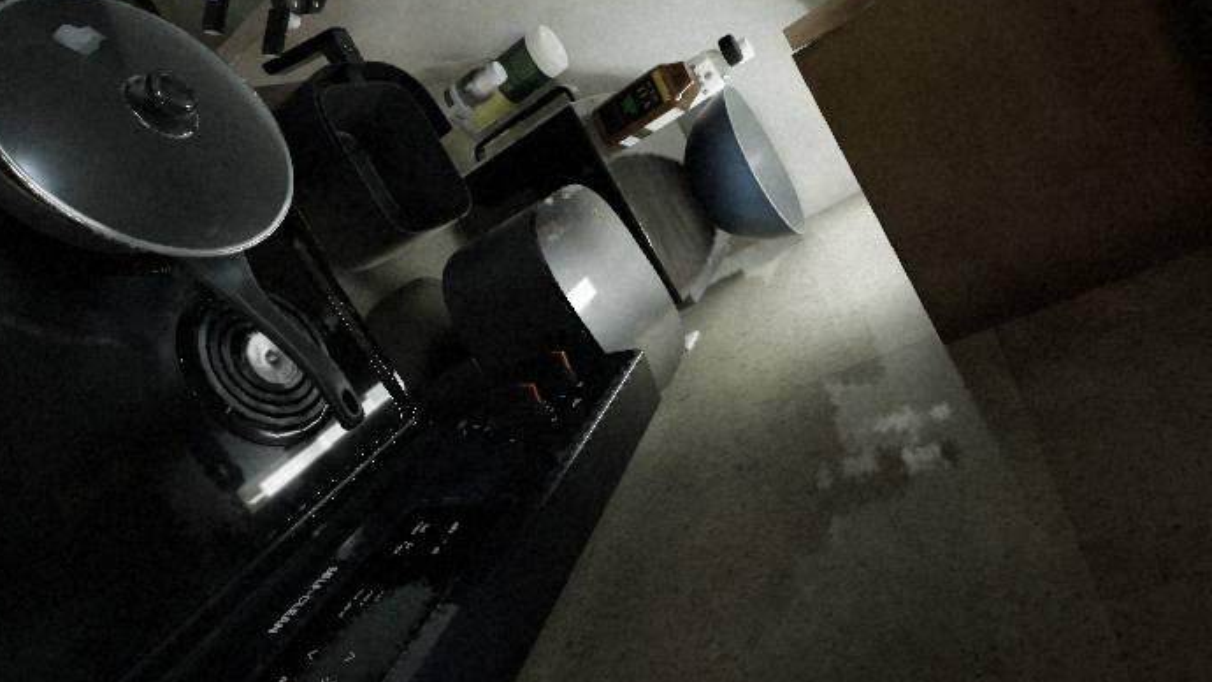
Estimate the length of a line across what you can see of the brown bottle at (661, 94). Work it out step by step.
Physical size ≈ 19.6 cm
Edges: (599, 136), (722, 54)
Size in the image = √((722 − 599)² + (136 − 54)²) = 148 px
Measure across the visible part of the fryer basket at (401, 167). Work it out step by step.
Physical size ≈ 28.8 cm
Edges: (305, 41), (416, 245)
Size in the image = √((416 − 305)² + (245 − 41)²) = 232 px
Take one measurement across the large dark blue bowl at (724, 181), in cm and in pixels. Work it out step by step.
Physical size ≈ 24.6 cm
Edges: (702, 110), (767, 240)
Size in the image = √((767 − 702)² + (240 − 110)²) = 145 px
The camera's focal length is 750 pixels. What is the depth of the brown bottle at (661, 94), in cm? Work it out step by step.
Distance = focal length × physical size ÷ size in the image = 750 × 19.6 ÷ 148 = 99.3 cm
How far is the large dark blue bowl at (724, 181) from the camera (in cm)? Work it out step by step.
Distance = focal length × physical size ÷ size in the image = 750 × 24.6 ÷ 145 = 127.2 cm
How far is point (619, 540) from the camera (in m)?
0.653
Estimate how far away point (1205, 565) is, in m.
0.319
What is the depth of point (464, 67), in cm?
147.1
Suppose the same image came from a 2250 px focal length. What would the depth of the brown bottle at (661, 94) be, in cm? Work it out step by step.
Distance = focal length × physical size ÷ size in the image = 2250 × 19.6 ÷ 148 = 298.0 cm
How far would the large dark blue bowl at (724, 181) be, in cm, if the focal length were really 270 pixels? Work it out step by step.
Distance = focal length × physical size ÷ size in the image = 270 × 24.6 ÷ 145 = 45.8 cm
